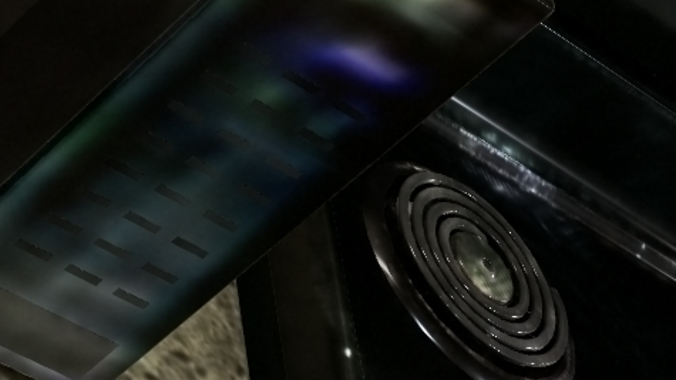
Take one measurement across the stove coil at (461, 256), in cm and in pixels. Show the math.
Physical size ≈ 14.7 cm
Edge pixels: (398, 193), (560, 355)
Size in the image = √((560 − 398)² + (355 − 193)²) = 229 px
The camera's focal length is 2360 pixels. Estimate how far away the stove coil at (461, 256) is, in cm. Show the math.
Depth = focal length × physical size ÷ size in the image = 2360 × 14.7 ÷ 229 = 151.5 cm
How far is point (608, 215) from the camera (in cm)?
168.9
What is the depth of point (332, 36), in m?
1.039
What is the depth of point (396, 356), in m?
1.377
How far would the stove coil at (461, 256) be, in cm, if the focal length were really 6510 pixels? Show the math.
Depth = focal length × physical size ÷ size in the image = 6510 × 14.7 ÷ 229 = 417.9 cm
